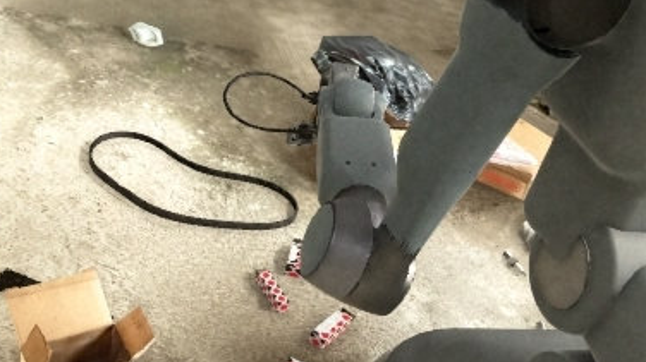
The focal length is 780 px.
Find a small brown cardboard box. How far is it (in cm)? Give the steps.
Position in the image: (48, 311)
Edge pixels: (20, 355), (145, 317)
Apparent size = √((145 − 20)² + (355 − 317)²) = 131 px
Actual size ≈ 19.2 cm
Distance from the camera = focal length × actual size / apparent size = 780 × 19.2 / 131 = 114.3 cm
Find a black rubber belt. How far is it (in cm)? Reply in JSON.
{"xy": [140, 203], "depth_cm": 158.4}
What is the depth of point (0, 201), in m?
1.53
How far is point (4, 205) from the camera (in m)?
1.52
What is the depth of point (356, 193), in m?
0.93
